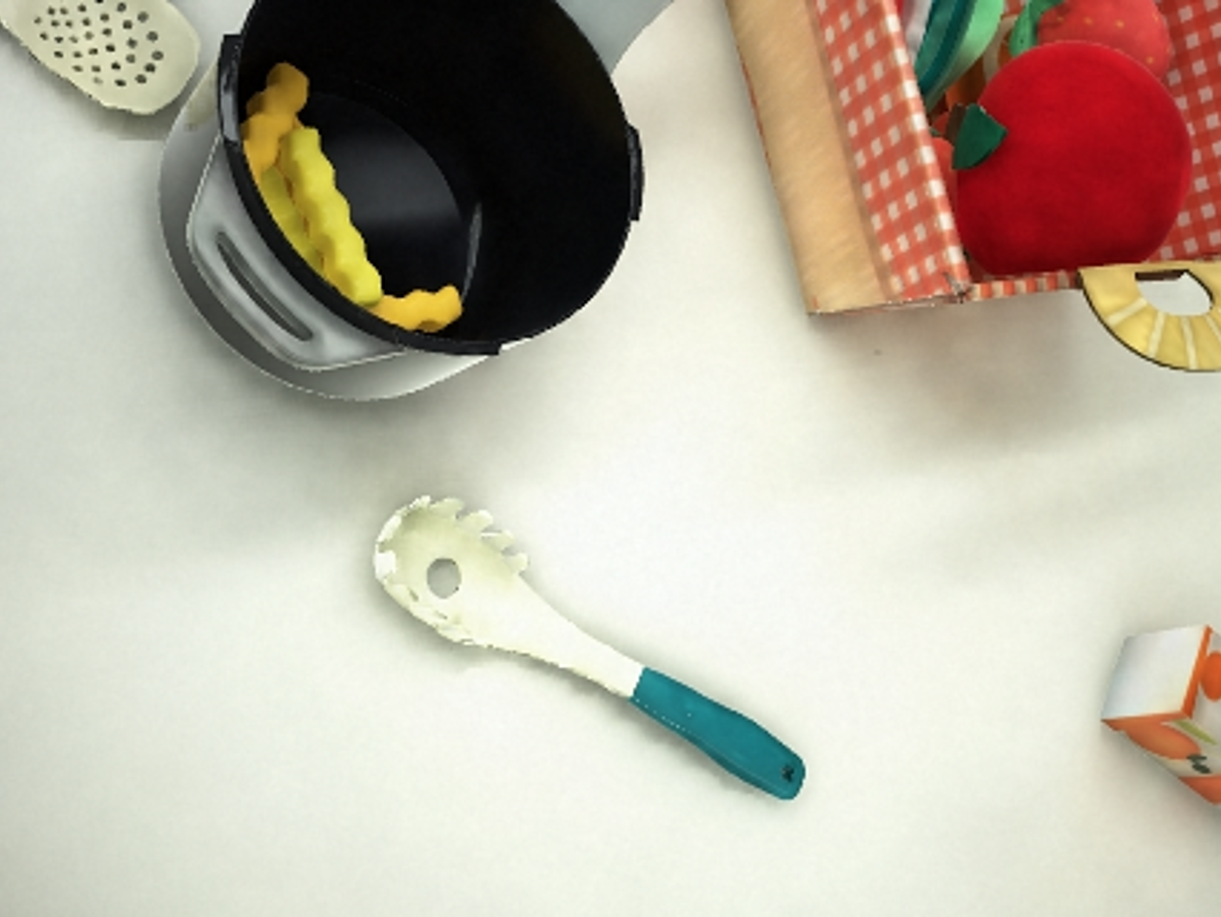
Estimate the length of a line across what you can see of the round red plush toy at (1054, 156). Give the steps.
True size ≈ 8.0 cm
Endpoints: (952, 168), (1192, 141)
Size in pixels = √((1192 - 952)² + (168 - 141)²) = 242 px
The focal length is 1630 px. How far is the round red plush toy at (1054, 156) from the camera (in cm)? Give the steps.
Depth = focal length · true size / size in pixels = 1630 · 8.0 / 242 = 53.9 cm
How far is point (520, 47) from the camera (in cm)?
47.2
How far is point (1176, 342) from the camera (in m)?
0.526
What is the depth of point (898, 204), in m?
0.515
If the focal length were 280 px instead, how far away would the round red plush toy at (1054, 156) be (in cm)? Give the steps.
Depth = focal length · true size / size in pixels = 280 · 8.0 / 242 = 9.3 cm
